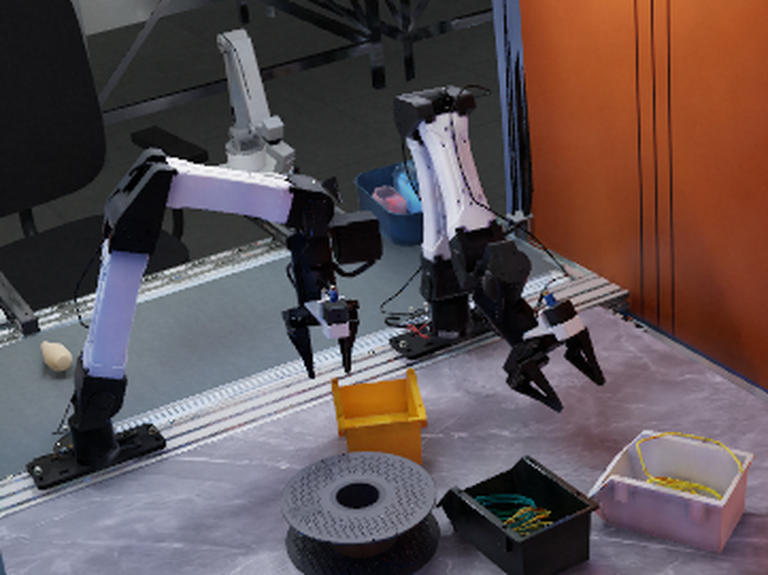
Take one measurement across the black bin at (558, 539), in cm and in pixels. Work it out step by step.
True size ≈ 16.6 cm
Edges: (483, 481), (580, 562)
Apparent size = sqrt((580 - 483)^2 + (562 - 481)^2) = 126 px
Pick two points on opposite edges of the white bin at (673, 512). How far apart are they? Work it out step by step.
True size ≈ 17.0 cm
Edges: (606, 469), (744, 505)
Apparent size = sqrt((744 - 606)^2 + (505 - 469)^2) = 143 px
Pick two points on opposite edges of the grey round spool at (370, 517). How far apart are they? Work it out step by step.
True size ≈ 17.6 cm
Edges: (289, 526), (431, 512)
Apparent size = sqrt((431 - 289)^2 + (526 - 512)^2) = 143 px
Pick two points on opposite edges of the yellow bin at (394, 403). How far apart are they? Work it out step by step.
True size ≈ 12.1 cm
Edges: (336, 425), (425, 415)
Apparent size = sqrt((425 - 336)^2 + (425 - 415)^2) = 90 px
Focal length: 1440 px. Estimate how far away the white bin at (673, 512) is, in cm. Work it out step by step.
Depth = focal length * true size / apparent size = 1440 * 17.0 / 143 = 171.2 cm
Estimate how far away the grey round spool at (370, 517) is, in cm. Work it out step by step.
Depth = focal length * true size / apparent size = 1440 * 17.6 / 143 = 177.2 cm
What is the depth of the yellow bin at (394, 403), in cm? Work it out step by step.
Depth = focal length * true size / apparent size = 1440 * 12.1 / 90 = 193.6 cm
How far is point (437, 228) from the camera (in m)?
2.204
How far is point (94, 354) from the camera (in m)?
2.019
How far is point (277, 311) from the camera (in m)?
2.472
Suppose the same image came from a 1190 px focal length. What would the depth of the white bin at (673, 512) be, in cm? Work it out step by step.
Depth = focal length * true size / apparent size = 1190 * 17.0 / 143 = 141.5 cm
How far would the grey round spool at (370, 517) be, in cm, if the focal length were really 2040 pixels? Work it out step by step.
Depth = focal length * true size / apparent size = 2040 * 17.6 / 143 = 251.1 cm
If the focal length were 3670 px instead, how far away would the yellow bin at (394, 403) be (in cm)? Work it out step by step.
Depth = focal length * true size / apparent size = 3670 * 12.1 / 90 = 493.4 cm
